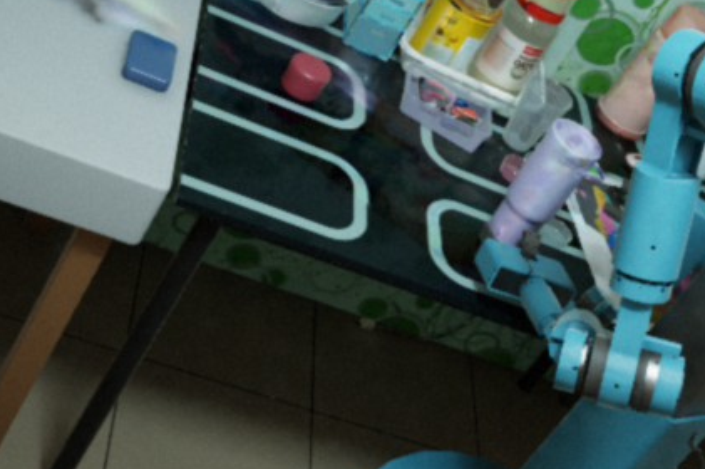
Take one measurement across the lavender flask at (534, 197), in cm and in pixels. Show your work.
True size ≈ 8.7 cm
Edge pixels: (512, 181), (557, 214)
Size in the image = √((557 − 512)² + (214 − 181)²) = 56 px
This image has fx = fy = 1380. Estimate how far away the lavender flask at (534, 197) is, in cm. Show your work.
Depth = focal length × true size / size in the image = 1380 × 8.7 / 56 = 214.4 cm
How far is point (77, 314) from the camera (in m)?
2.70
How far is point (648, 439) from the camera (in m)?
2.02
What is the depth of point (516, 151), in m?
2.51
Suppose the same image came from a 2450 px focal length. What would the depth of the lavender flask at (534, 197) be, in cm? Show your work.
Depth = focal length × true size / size in the image = 2450 × 8.7 / 56 = 380.6 cm
